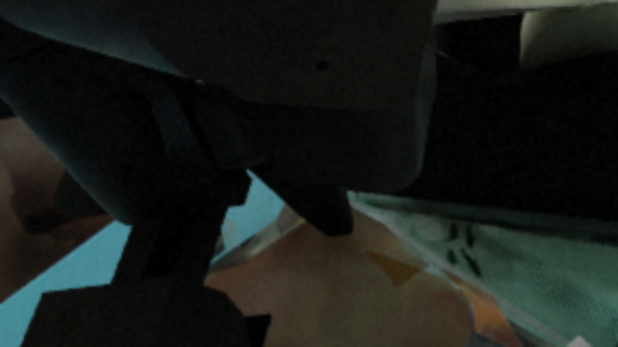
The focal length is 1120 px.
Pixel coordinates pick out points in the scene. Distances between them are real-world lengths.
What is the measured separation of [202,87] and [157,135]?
22mm

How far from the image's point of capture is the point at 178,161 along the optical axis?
289 millimetres

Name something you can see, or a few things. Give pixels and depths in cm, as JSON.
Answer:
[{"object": "black tape dispenser", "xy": [580, 137], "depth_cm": 48.9}]

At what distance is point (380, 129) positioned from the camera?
27.1cm

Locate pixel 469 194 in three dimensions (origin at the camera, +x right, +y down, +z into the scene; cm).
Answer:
(7.5, 1.0, 52.0)

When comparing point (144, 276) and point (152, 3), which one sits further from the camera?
point (144, 276)

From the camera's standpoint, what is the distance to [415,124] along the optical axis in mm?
278

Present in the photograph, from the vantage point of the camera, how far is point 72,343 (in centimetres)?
28.3

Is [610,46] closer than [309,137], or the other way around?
[309,137]

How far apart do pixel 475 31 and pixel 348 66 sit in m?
0.247

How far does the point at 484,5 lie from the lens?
469 mm

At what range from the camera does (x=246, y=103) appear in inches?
10.80

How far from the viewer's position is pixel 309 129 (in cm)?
27.6

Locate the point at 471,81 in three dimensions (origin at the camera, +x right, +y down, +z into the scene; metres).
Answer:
(0.069, -0.039, 0.480)

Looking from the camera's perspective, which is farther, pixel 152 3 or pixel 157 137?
pixel 157 137

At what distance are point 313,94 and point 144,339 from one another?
0.236 feet

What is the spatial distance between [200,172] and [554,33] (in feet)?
0.743

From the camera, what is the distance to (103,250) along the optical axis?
469 millimetres
